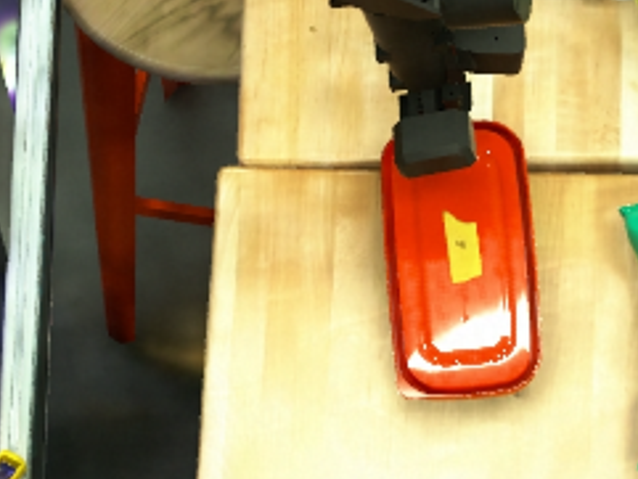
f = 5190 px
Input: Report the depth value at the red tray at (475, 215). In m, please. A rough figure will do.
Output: approx. 4.1 m
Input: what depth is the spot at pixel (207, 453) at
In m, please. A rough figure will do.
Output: approx. 4.1 m
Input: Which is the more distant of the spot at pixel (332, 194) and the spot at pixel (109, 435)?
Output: the spot at pixel (109, 435)
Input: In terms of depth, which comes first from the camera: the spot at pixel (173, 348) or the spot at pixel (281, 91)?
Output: the spot at pixel (281, 91)
